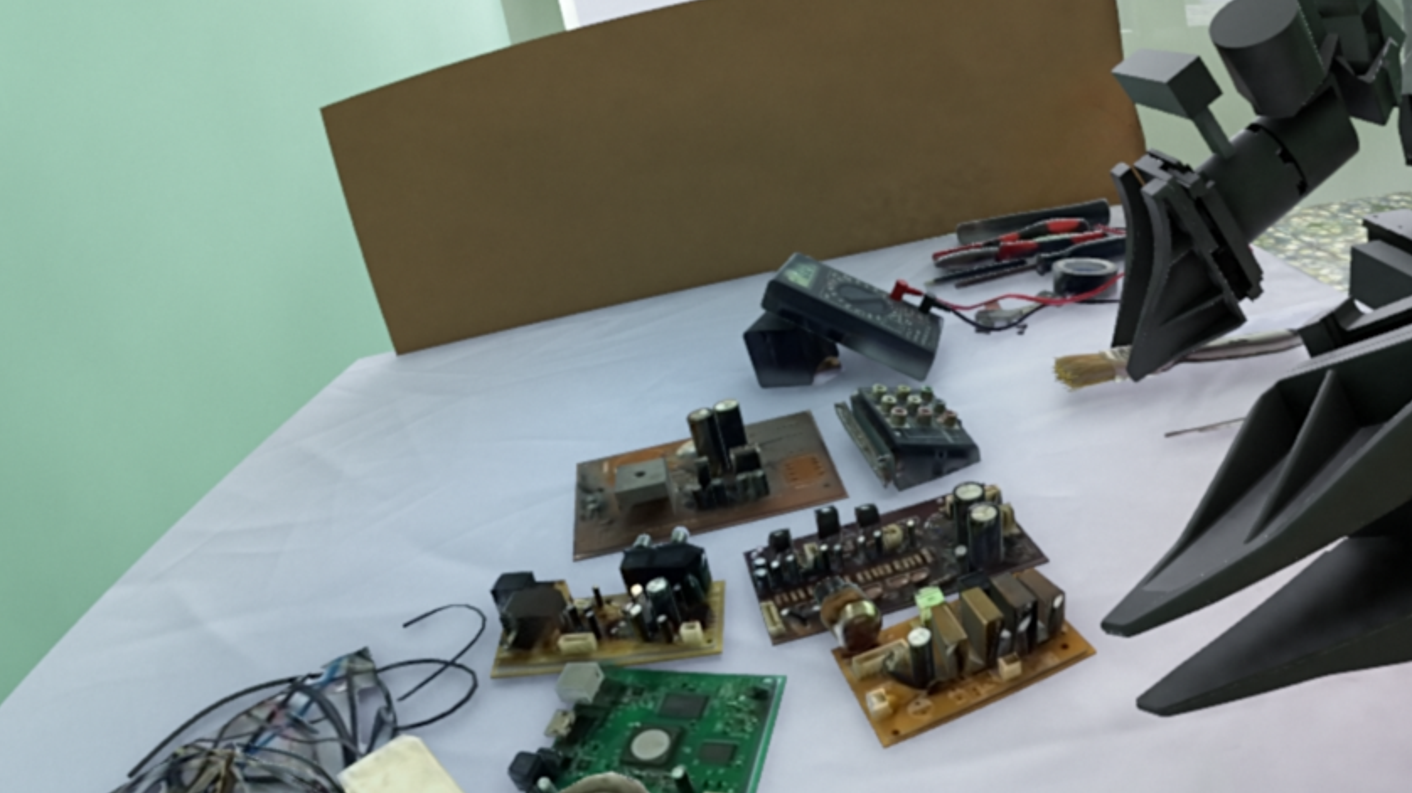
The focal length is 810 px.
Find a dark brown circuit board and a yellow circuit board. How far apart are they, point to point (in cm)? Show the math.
Dark brown circuit board: pixel (812, 585), depth: about 37.0 cm
Yellow circuit board: pixel (548, 628), depth: about 35.5 cm
Offset in the image plane: about 12.5 cm
Depth offset = 37.0 - 35.5 = 1.5 cm
Total distance = sqrt(offset in the image plane^2 + depth offset^2) = sqrt(12.5^2 + 1.5^2) = 12.6 cm
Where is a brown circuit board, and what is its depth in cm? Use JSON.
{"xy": [711, 499], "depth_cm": 46.0}
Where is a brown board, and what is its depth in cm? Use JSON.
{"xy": [745, 179], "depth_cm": 83.1}
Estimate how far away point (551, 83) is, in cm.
78.3
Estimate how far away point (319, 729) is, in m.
0.310
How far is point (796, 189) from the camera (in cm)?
83.8
